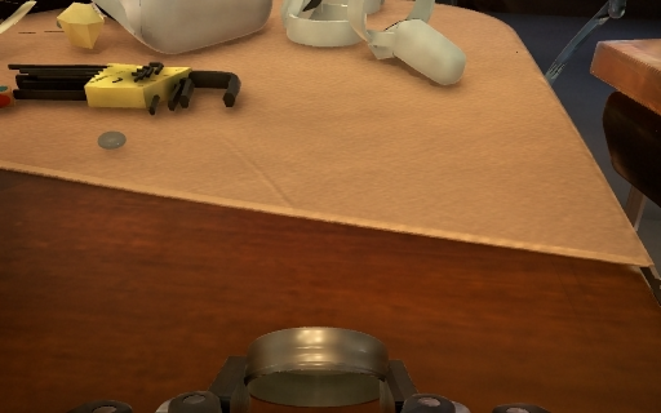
1. What move in the gripper's own frame would carry the fingertips to the controller at x=433, y=49?
Looks like 3.8in right, 7.4in up and 13.3in forward.
2. Where does the pebble lie vertically with respect to the gripper's line of approach, according to the wrist camera?
Jog 3.7in up.
3. In this picture, how far from the camera is the pebble?
Roughly 15.3in from the viewpoint.
4. Which way should the end effector shift to line up with the pebble, left or right?
Pretty sure it's left.
